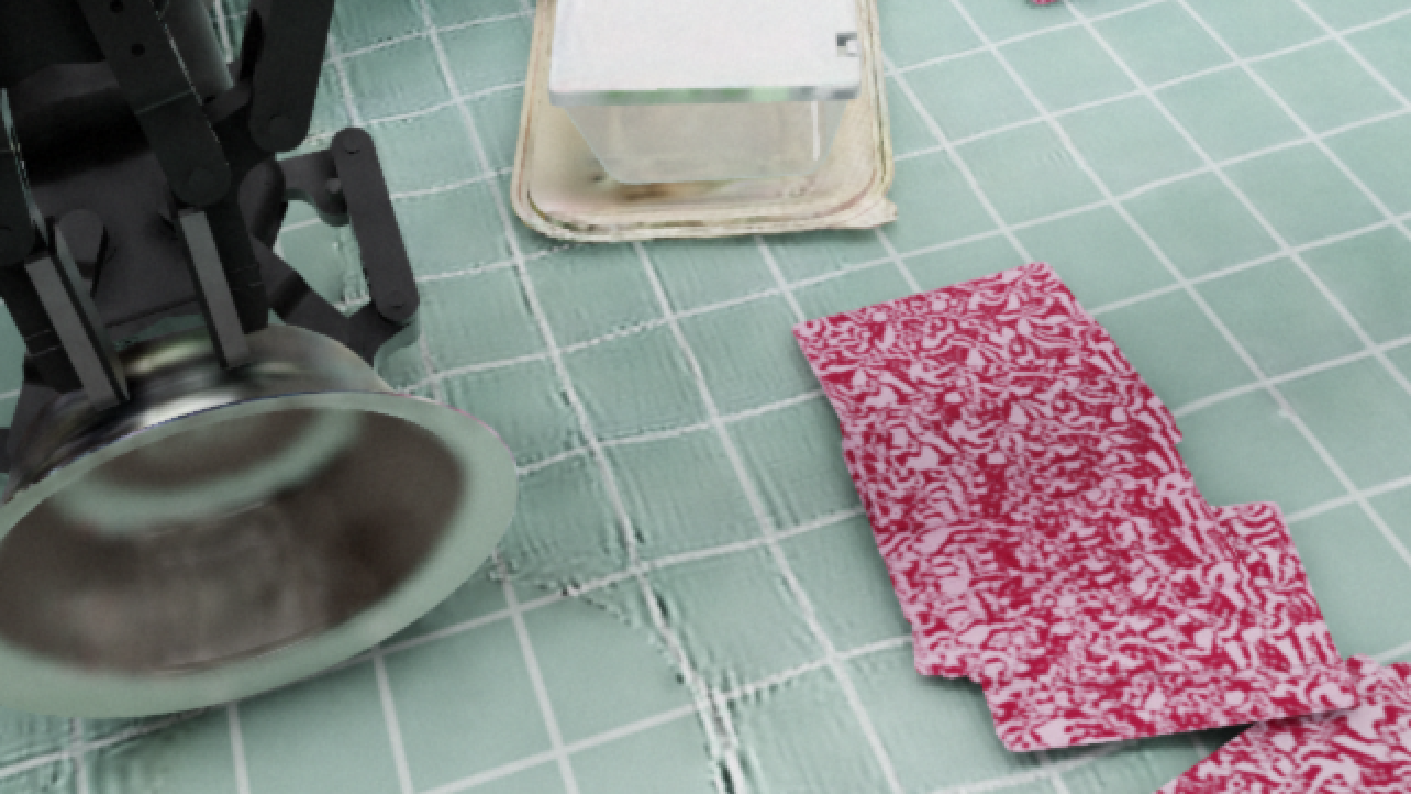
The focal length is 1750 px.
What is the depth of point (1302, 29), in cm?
64.3
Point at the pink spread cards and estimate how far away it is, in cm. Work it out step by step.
Position in the image: (1271, 627)
Edge pixels: (914, 662), (1316, 601)
Apparent size = √((1316 − 914)² + (662 − 601)²) = 407 px
Real size ≈ 10.5 cm
Distance = focal length × real size ÷ apparent size = 1750 × 10.5 ÷ 407 = 45.1 cm
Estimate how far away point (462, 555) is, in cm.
44.6
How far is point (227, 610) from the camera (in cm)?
45.3
